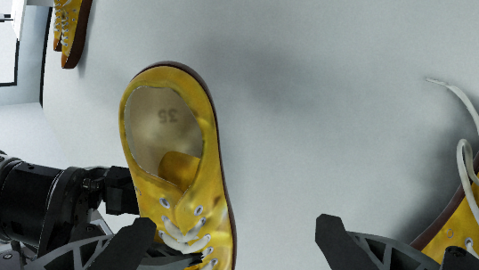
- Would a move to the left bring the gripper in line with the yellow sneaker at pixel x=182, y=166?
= Yes
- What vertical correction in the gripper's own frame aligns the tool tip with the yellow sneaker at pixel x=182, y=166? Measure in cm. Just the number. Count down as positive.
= -1.9
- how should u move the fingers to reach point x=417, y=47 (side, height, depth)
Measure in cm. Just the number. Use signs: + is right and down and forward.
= +15.7, -10.8, +8.0
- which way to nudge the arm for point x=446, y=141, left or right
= right
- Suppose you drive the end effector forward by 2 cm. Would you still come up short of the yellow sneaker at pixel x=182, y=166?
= Yes
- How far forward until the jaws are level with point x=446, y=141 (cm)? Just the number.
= 6.2
